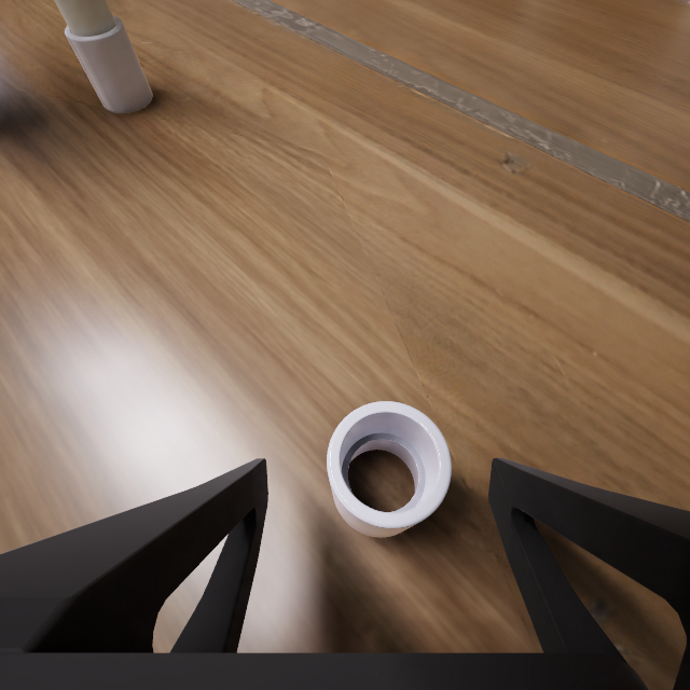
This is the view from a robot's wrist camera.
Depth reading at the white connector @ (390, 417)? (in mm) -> 112
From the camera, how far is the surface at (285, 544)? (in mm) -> 129
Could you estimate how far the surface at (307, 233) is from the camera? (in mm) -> 201
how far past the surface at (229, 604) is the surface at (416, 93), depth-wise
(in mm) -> 183
